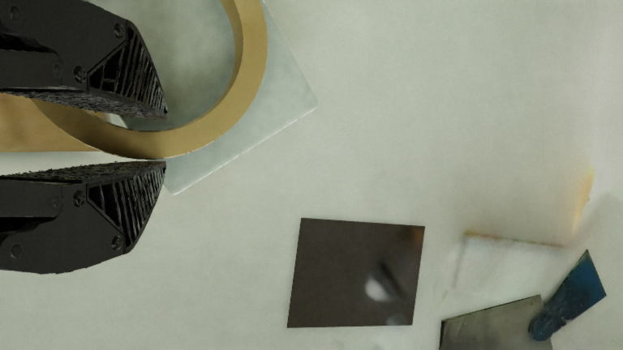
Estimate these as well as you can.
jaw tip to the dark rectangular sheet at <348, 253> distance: 202 mm
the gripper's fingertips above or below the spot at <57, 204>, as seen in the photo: above
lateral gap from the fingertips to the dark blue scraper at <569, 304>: 276 mm to the right
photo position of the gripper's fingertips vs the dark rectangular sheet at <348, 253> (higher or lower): higher
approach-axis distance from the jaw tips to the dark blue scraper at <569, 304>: 280 mm
